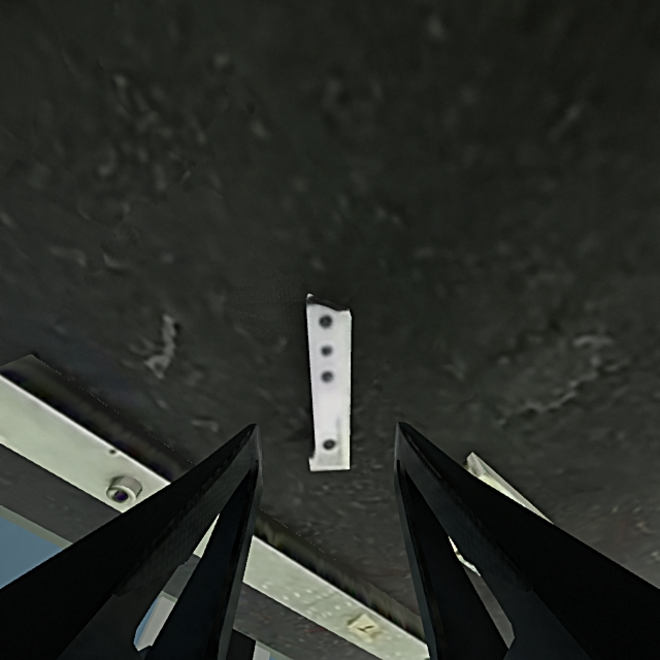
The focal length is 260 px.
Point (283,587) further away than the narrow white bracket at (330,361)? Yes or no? Yes
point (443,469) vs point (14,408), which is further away point (14,408)
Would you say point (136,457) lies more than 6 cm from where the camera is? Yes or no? Yes
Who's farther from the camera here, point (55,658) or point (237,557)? point (237,557)
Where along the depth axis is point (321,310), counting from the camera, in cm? 10
